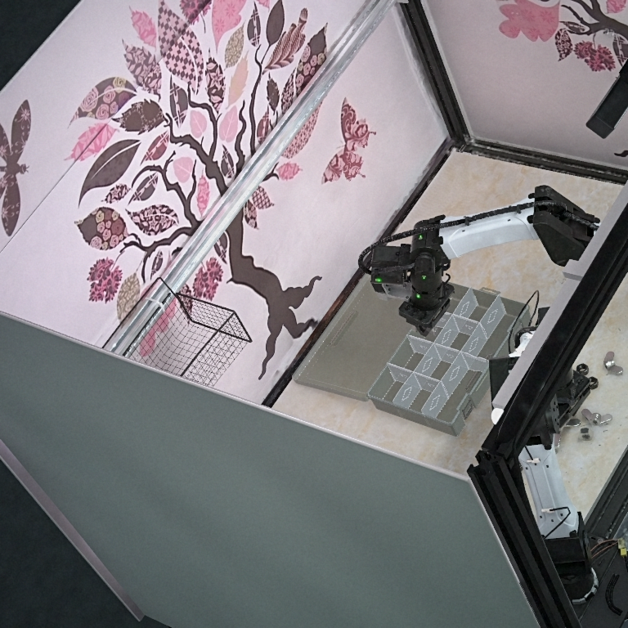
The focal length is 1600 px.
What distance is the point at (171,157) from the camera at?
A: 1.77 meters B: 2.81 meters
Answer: B
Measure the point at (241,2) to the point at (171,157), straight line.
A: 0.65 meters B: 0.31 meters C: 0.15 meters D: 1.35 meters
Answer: B
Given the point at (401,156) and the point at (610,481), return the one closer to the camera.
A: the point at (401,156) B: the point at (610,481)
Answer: B
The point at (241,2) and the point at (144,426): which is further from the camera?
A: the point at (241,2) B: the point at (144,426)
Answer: A
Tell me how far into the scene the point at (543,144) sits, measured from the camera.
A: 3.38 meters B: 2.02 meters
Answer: A
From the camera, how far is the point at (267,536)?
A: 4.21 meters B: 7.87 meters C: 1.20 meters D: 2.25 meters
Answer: D
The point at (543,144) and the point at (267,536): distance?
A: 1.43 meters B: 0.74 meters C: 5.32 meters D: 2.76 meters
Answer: A
